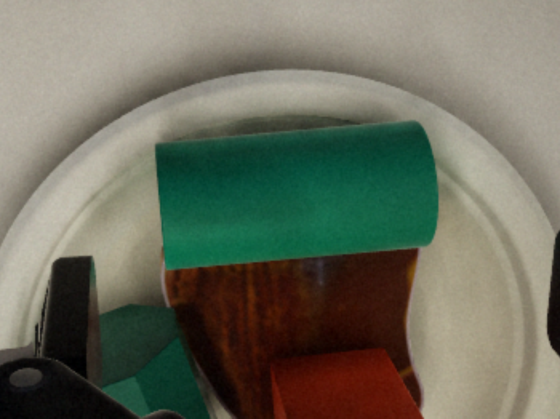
the green cylinder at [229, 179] vertical offset from gripper line, tool frame	up 0.3 cm
hand lateral shift for the green cylinder	left 1.1 cm
side offset from the gripper to the point at [108, 168]	left 3.7 cm
the green cylinder ahead of fingertips along the gripper's axis	3.9 cm
